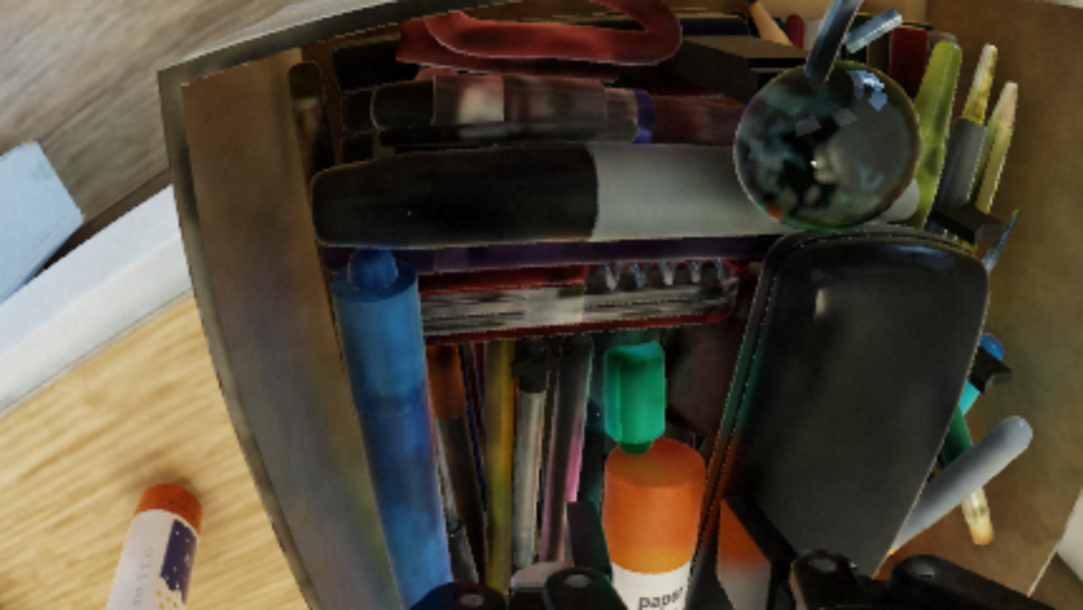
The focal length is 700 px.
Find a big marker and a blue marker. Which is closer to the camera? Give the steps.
Big marker: at (457, 197), depth ≈ 11.5 cm
Blue marker: at (389, 424), depth ≈ 13.8 cm
Depths: 11.5 < 13.8
Closer to the camera: big marker
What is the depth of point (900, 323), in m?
0.138
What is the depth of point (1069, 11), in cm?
12.7
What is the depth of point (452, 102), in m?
0.116
